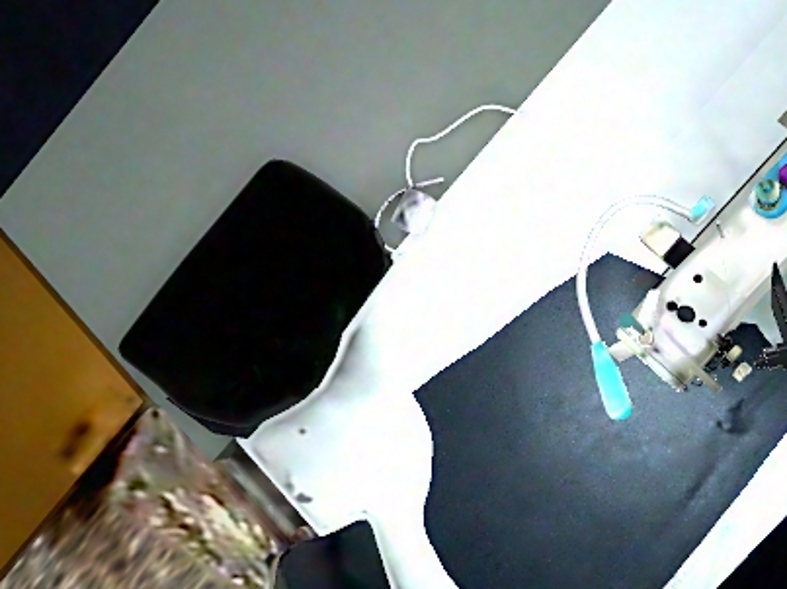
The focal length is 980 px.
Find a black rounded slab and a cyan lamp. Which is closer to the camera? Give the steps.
Black rounded slab: at (266, 279), depth ≈ 121.7 cm
Cyan lamp: at (606, 385), depth ≈ 98.1 cm
Compare the depths: 98.1 < 121.7
Answer: cyan lamp
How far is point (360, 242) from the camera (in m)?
1.250
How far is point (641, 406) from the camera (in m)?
1.163
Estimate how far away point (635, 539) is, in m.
1.146
